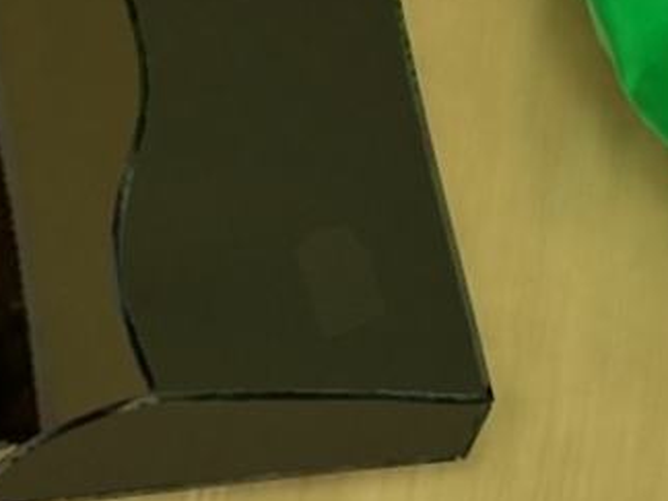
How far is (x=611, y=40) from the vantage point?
1696mm

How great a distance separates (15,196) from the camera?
66.60 inches

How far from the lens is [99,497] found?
162.8 cm

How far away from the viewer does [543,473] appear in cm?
167.8

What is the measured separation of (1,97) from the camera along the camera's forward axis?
5.627ft

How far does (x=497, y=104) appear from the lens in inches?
69.51
